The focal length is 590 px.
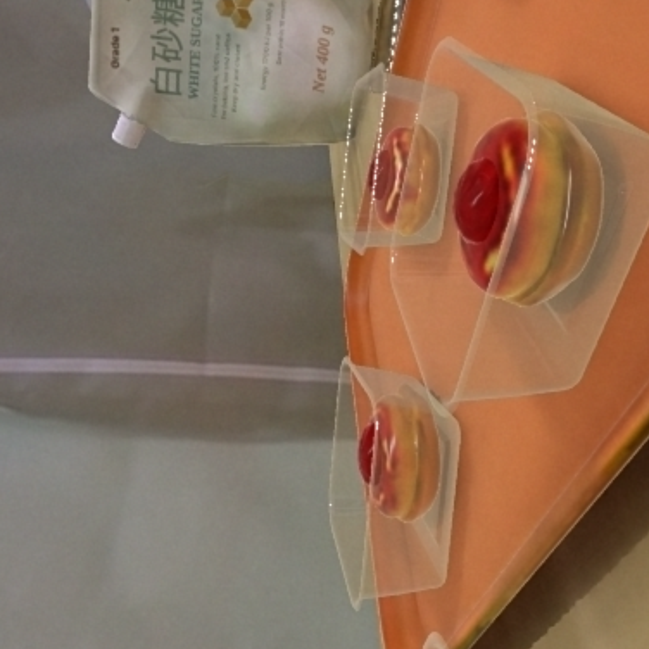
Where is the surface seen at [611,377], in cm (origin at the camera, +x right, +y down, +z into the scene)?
(5.5, 0.9, 11.9)

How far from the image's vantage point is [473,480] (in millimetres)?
184

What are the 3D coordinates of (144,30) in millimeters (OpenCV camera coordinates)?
(-124, -203, 380)

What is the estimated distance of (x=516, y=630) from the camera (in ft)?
0.529

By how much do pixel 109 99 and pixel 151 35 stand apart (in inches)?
2.17

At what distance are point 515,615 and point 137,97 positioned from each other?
0.377 m

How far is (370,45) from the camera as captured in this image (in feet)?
1.230

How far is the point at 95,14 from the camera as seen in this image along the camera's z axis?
37.8 centimetres

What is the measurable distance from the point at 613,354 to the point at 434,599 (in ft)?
0.428

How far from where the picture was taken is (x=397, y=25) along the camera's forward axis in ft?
0.874

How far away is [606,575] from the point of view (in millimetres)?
125

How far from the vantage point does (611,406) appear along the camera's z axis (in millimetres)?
119

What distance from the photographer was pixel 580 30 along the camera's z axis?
0.425 ft
